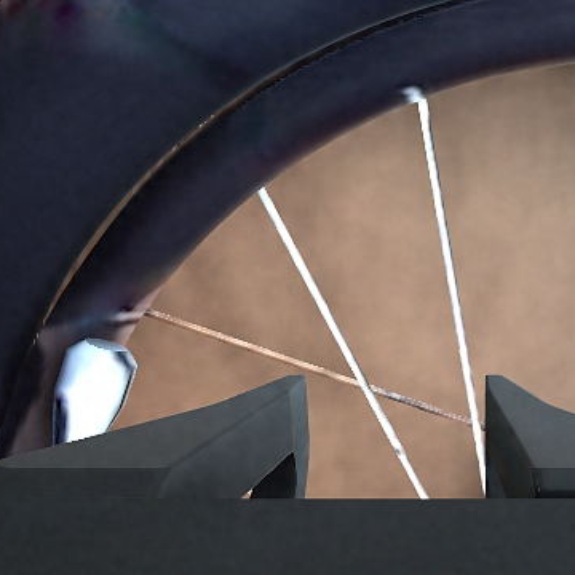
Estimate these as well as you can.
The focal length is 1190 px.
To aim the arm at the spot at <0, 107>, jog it 9.0cm left and 2.6cm up.
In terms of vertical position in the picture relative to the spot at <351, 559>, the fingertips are further up.
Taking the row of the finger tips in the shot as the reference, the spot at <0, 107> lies above it.
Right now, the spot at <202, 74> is 11.0cm from the gripper tips.
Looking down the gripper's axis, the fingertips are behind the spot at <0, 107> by 8.8cm.
